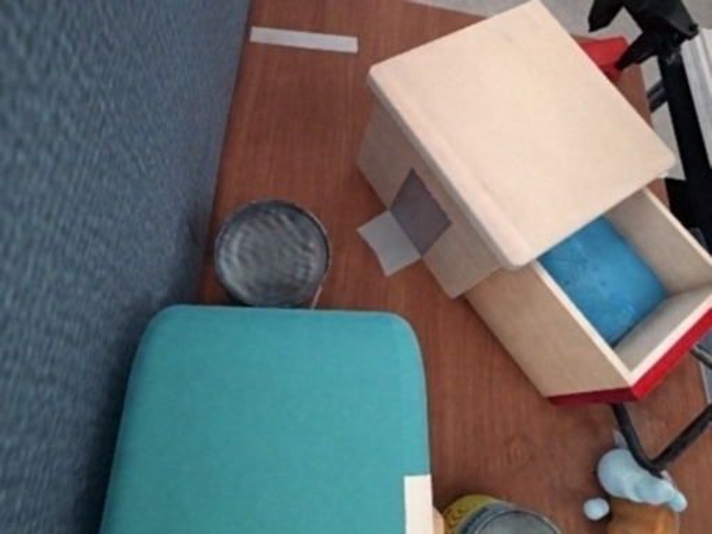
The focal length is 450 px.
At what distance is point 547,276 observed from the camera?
0.263m

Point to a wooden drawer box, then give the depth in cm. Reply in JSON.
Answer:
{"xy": [486, 148], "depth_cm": 26.6}

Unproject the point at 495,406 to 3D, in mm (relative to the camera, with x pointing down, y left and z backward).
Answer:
(99, -99, -319)

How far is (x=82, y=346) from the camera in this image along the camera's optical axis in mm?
143

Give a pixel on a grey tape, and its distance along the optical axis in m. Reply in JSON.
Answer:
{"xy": [406, 244], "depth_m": 0.347}

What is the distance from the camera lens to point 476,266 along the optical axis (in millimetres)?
288

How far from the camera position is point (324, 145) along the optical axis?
0.365m

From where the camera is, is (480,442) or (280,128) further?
(280,128)

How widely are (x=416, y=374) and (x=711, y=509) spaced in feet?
1.013

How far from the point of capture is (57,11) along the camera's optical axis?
10.9cm

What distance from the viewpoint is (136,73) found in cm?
16.2

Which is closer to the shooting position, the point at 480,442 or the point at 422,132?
the point at 422,132

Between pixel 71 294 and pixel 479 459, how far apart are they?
10.63 inches

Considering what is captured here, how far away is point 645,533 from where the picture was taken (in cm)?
27.9

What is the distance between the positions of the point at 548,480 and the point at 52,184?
331 mm

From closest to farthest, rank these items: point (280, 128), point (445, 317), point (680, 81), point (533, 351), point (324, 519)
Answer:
point (324, 519) → point (533, 351) → point (445, 317) → point (280, 128) → point (680, 81)

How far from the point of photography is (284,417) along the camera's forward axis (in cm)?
15.2

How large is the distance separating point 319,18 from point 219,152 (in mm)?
170

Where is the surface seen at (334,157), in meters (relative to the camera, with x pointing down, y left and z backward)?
(-0.088, 0.017, -0.363)
